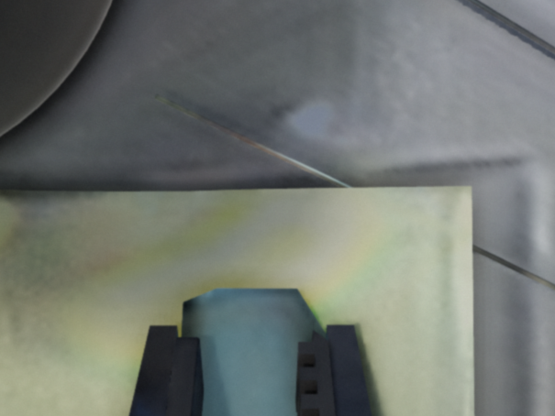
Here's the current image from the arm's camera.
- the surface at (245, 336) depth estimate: 10 centimetres
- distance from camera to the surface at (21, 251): 10 centimetres
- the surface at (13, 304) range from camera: 10 centimetres
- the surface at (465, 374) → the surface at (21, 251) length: 7 centimetres
